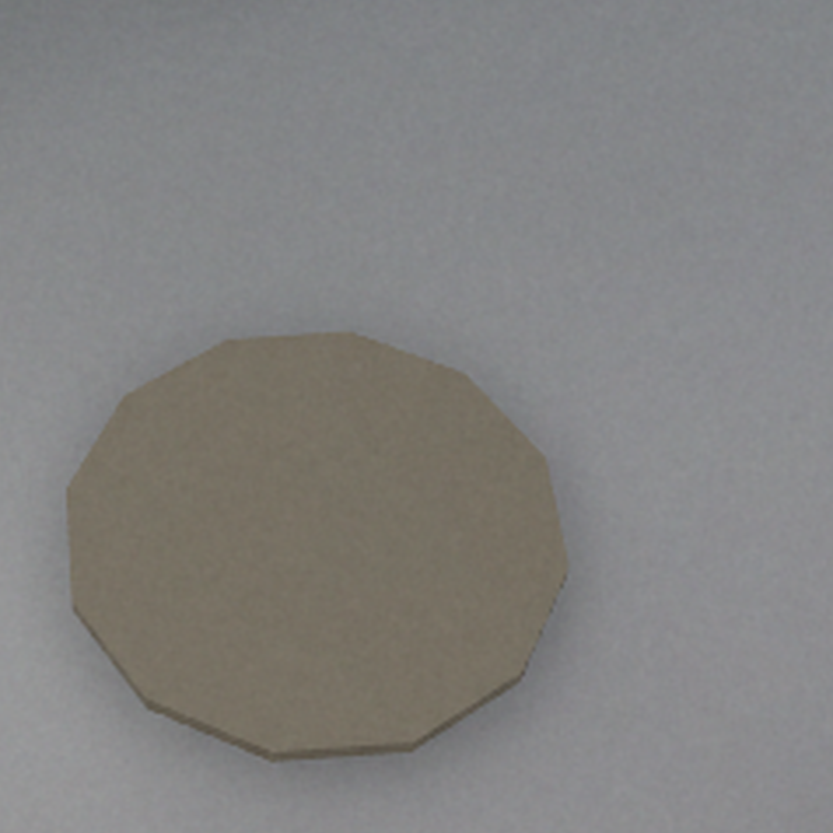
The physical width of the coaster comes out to 7 cm.
